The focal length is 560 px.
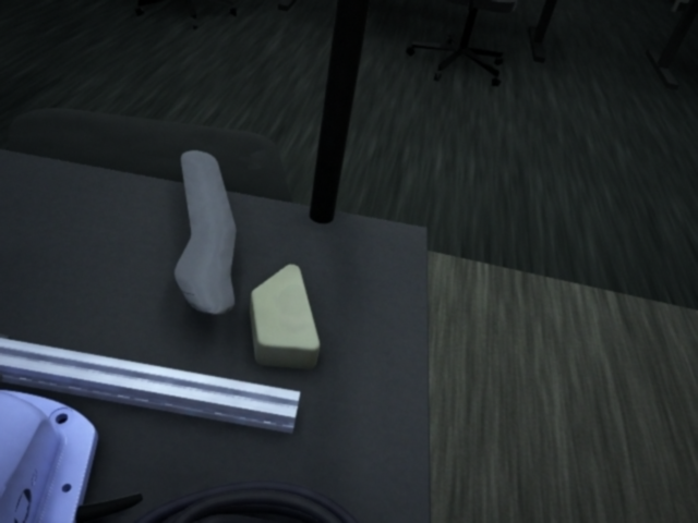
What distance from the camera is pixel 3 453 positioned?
32.4cm

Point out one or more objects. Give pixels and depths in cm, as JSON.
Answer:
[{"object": "cream trapezoidal block", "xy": [289, 331], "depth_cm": 49.8}, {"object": "gray elongated bent rod", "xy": [212, 219], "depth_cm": 56.1}]

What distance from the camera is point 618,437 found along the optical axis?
1610mm

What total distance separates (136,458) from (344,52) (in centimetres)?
39.1

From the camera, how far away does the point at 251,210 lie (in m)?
0.66

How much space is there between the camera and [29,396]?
426mm

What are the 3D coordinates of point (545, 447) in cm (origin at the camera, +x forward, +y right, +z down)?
(155.3, 54.6, 51.6)

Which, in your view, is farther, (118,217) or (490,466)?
(490,466)

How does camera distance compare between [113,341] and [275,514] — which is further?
[113,341]

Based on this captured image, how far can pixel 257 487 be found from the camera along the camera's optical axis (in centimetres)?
40.8

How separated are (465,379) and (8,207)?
1371 mm

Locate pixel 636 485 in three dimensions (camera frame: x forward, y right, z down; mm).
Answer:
(1502, 771, 602)

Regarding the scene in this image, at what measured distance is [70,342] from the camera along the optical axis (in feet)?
1.59

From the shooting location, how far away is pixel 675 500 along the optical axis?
148.4 centimetres

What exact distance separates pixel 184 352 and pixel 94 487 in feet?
0.43

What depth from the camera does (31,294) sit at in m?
0.52

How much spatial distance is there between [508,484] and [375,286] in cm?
109.2

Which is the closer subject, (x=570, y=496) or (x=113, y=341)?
(x=113, y=341)
